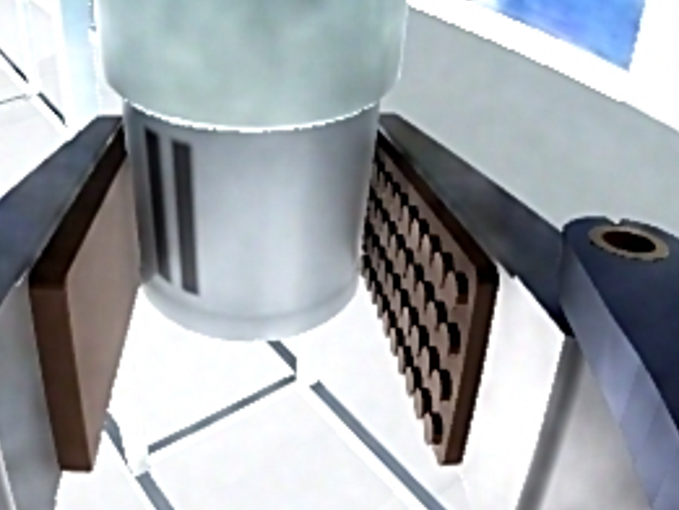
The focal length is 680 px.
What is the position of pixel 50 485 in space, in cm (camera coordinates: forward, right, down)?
(5.2, -2.4, 2.0)

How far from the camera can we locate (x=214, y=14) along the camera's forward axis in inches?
2.27

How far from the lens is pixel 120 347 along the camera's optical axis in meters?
0.073

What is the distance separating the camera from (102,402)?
61 millimetres

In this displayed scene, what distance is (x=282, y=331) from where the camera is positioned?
0.286 feet

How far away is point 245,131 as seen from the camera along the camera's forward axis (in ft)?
0.223

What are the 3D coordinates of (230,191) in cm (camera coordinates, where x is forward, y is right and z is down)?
(7.3, -1.2, -0.7)

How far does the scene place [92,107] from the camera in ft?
2.846

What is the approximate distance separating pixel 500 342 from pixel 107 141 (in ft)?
0.182

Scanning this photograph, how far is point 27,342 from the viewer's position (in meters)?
0.047

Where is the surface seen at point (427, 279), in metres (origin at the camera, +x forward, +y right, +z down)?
(0.066, 0.009, 0.002)

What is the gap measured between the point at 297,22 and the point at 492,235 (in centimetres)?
2.6

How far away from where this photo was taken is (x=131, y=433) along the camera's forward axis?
1.311 m

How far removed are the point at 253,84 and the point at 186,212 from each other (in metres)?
0.020

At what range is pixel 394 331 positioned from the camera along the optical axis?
0.075 m
